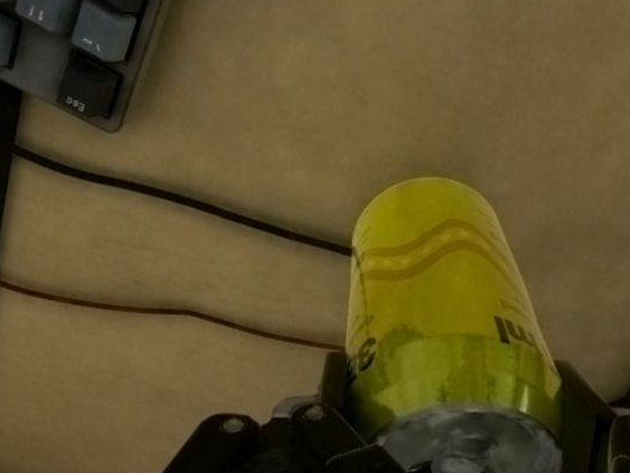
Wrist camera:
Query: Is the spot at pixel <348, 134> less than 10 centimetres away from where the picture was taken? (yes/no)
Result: No.
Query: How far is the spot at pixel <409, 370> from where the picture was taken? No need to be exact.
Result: About 12 centimetres.
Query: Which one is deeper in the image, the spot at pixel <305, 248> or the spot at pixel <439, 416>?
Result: The spot at pixel <305, 248>.
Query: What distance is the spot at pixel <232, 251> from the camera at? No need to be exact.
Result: About 28 centimetres.
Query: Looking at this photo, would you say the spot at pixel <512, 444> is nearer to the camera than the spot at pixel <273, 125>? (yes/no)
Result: Yes.
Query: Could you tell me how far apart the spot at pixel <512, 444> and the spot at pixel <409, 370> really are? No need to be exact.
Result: About 3 centimetres.
